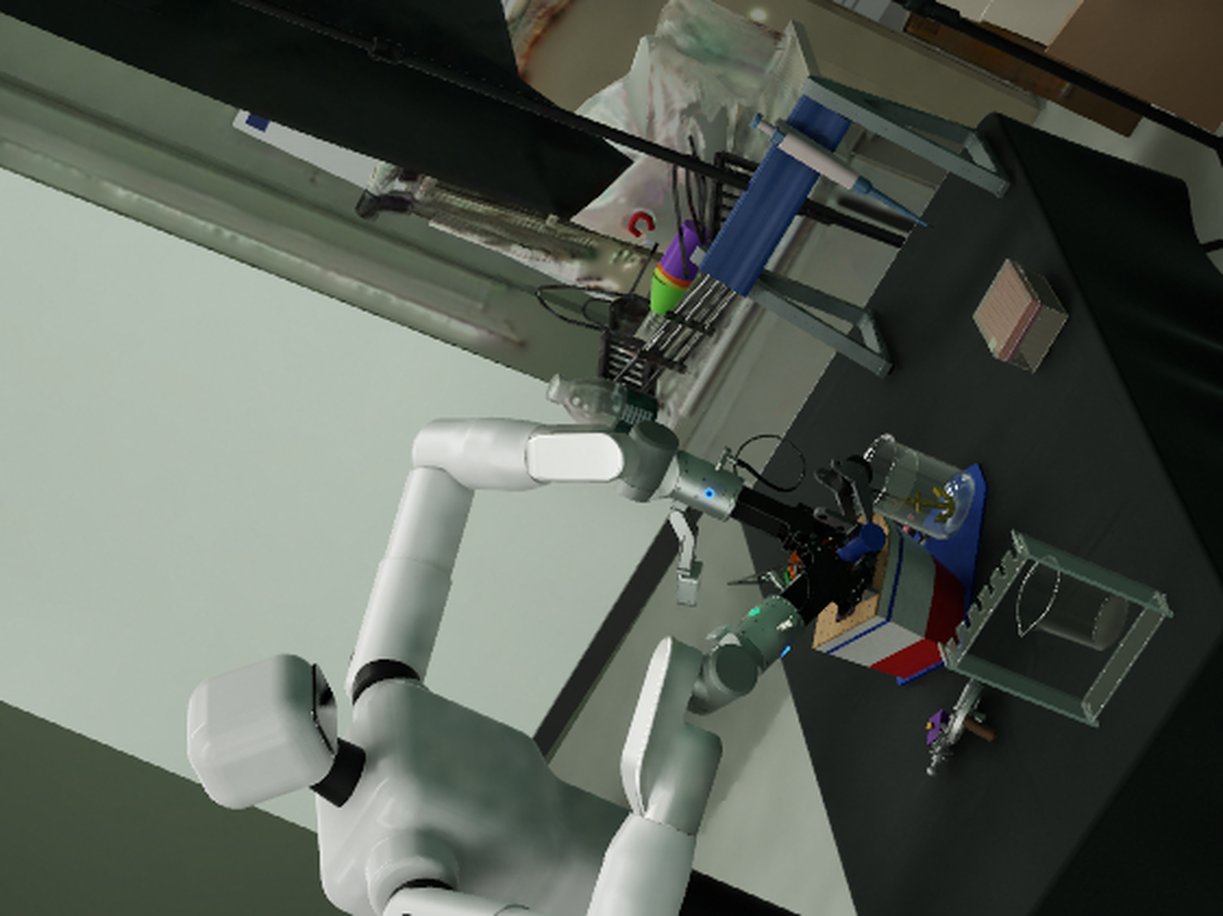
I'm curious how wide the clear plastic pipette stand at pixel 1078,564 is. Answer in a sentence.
I'd say 18cm.
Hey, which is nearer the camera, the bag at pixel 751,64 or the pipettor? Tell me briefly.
Should be the pipettor.
